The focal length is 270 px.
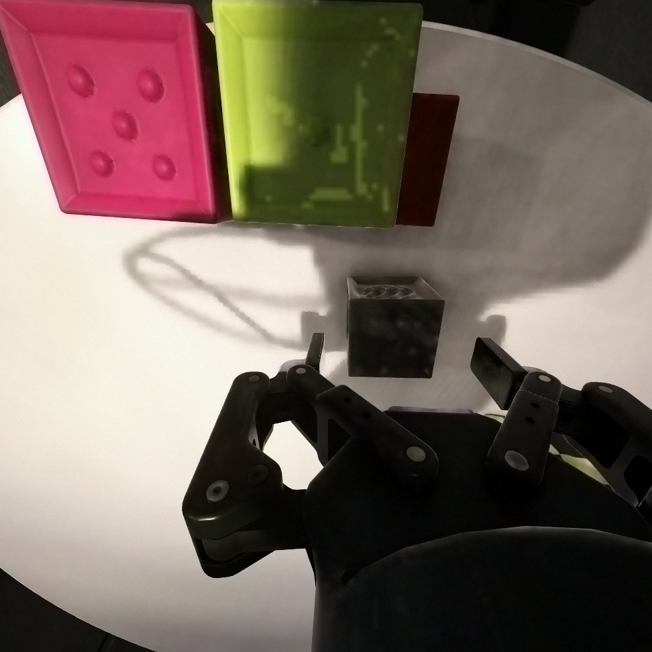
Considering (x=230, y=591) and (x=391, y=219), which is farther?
(x=230, y=591)

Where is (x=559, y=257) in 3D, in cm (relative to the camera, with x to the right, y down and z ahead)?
(16.5, -4.9, 19.0)

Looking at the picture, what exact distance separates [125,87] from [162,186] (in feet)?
0.086

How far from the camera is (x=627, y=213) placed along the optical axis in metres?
0.176

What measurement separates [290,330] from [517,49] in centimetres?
22.0

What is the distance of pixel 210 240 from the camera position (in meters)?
0.199

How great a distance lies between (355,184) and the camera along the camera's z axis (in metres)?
0.087

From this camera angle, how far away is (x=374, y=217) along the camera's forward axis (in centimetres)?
8.8

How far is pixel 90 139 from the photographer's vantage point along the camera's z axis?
0.283ft

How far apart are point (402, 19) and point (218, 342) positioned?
22.0cm

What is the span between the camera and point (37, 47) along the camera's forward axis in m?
0.077

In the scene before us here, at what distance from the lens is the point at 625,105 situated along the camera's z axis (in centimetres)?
15.3

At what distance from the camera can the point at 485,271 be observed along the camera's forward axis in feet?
0.646

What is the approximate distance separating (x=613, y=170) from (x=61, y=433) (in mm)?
520

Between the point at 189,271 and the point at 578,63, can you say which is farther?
the point at 578,63

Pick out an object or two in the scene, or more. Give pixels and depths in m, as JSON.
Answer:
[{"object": "pink cube", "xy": [119, 83], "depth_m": 0.080}, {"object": "yellow green cube", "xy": [340, 147], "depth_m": 0.083}, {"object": "grey cube", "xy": [381, 317], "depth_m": 0.164}]

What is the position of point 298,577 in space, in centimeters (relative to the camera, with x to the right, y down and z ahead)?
(-3.9, 35.5, 38.8)

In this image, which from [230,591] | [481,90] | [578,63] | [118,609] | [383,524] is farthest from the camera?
[578,63]
